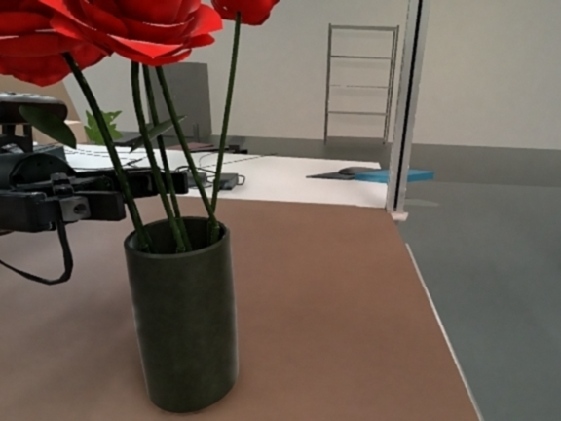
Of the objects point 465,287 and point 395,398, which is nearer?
point 395,398

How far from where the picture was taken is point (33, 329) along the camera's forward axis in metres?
0.482

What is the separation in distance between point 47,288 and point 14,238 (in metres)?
0.244

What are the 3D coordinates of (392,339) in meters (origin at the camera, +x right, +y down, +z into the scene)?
(0.143, 0.163, 0.440)

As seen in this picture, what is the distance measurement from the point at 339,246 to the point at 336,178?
0.505m

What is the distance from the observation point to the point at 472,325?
1.555 meters

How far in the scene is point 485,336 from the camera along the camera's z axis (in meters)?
1.480

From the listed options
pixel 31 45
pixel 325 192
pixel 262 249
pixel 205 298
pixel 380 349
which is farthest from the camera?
pixel 325 192

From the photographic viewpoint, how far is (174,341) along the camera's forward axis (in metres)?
0.321

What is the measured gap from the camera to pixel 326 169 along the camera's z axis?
1.299 m

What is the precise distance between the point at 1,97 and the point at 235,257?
39.8 cm

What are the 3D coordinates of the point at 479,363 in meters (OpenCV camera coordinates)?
(0.788, 0.606, 1.337)

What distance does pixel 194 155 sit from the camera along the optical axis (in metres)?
1.495

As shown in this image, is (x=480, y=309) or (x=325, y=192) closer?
(x=325, y=192)

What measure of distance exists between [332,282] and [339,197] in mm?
454

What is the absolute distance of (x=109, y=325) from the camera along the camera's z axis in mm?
484

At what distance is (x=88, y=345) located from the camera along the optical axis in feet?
1.480

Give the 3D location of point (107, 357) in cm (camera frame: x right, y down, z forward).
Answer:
(-19.5, 16.7, 43.1)

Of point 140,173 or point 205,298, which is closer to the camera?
point 205,298

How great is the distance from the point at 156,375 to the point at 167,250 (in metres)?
0.116

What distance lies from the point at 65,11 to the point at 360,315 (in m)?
0.444

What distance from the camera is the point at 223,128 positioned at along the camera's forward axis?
347 millimetres

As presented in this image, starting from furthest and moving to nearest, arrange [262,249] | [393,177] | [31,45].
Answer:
[393,177]
[262,249]
[31,45]
